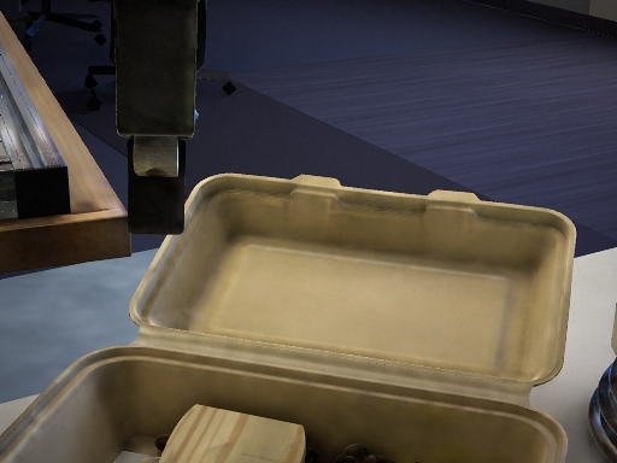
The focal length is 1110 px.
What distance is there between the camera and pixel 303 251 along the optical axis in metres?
0.664

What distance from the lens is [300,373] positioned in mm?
544

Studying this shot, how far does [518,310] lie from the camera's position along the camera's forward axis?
0.614 metres

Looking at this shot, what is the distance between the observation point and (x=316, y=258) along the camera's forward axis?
65.5 cm

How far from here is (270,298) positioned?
63.0cm

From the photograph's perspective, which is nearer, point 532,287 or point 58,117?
point 532,287

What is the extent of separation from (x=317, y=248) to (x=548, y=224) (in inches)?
5.38

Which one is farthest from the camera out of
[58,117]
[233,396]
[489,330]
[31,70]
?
[31,70]

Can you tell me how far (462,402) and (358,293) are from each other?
0.122 m

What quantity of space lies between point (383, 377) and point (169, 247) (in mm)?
159

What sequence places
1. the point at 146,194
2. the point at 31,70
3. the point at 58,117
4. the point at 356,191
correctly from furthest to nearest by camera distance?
the point at 31,70 → the point at 58,117 → the point at 356,191 → the point at 146,194

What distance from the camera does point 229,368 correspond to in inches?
21.77

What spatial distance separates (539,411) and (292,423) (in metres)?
0.117

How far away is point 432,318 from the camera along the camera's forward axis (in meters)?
0.609

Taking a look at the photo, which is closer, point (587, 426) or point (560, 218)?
point (587, 426)

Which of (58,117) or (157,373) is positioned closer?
(157,373)

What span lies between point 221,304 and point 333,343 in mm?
72

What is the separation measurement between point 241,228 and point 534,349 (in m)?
0.201

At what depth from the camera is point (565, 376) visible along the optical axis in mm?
634

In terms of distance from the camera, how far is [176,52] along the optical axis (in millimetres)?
369

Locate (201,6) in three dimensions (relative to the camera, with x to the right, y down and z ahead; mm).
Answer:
(-39, -82, 404)

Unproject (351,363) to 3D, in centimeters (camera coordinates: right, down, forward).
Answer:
(2.1, 6.5, 54.6)

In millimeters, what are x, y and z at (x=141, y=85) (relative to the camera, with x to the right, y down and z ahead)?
(-57, -50, 376)
